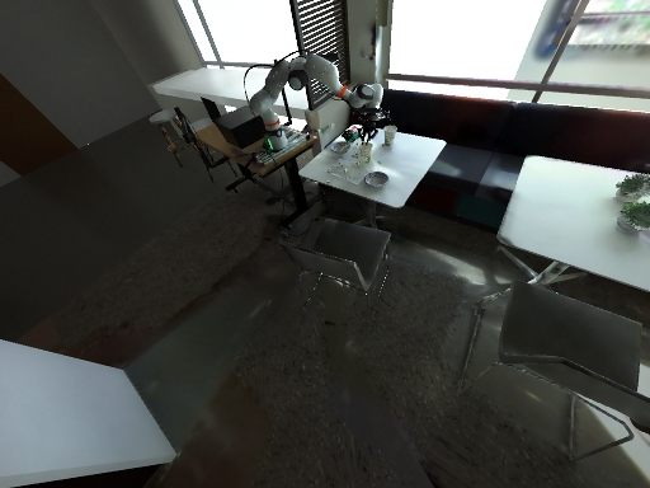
Checking: how far is the empty blue patterned bowl at <384, 179> from my camera right now? Answer: 1430 mm
If I'm looking through this camera, how far away is the chair at <580, 359>? Answer: 995 mm
Work out how far the empty blue patterned bowl at <384, 179> is from the plant at <641, 214>. Answer: 1067 mm
Along the viewing direction, how far away is point <526, 170>? Answer: 1313 mm
Judging by depth only, is the plant at <641, 214> nearer to the viewer than point <540, 187>? Answer: Yes
